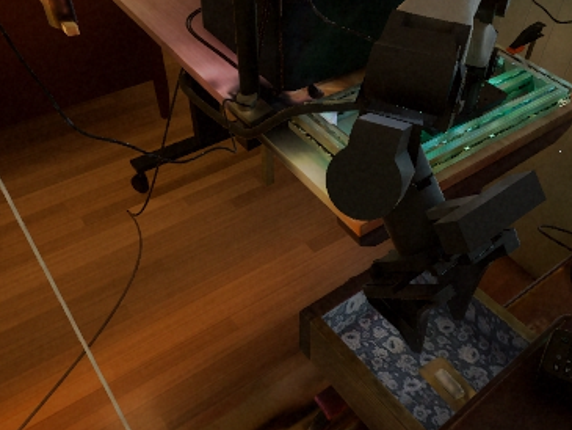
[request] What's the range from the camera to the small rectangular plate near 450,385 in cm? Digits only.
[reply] 54.3
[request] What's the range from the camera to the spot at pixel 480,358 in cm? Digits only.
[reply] 57.1
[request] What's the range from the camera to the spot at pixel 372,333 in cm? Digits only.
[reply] 60.0
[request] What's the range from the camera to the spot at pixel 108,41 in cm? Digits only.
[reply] 206.1
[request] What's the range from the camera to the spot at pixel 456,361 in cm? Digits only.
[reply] 57.0
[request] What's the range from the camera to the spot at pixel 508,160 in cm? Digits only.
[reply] 100.5
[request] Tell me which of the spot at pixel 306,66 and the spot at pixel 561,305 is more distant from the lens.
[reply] spot at pixel 306,66
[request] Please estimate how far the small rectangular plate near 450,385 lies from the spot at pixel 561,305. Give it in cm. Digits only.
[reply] 22.4
